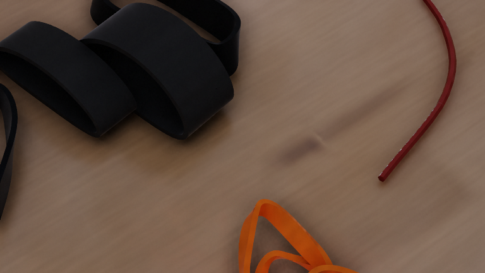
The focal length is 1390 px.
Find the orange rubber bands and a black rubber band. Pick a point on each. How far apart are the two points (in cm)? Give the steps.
Orange rubber bands: at (271, 213), depth ≈ 39.6 cm
Black rubber band: at (84, 83), depth ≈ 43.0 cm
Offset in the image plane ≈ 6.9 cm
Depth offset = 43.0 - 39.6 = 3.4 cm
Straight-line distance = sqrt(offset in the image plane^2 + depth offset^2) = sqrt(6.9^2 + 3.4^2) = 7.7 cm
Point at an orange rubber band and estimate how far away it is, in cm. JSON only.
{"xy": [264, 265], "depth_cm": 39.3}
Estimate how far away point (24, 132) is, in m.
0.44
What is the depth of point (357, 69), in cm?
46.1
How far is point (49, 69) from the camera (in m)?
0.43
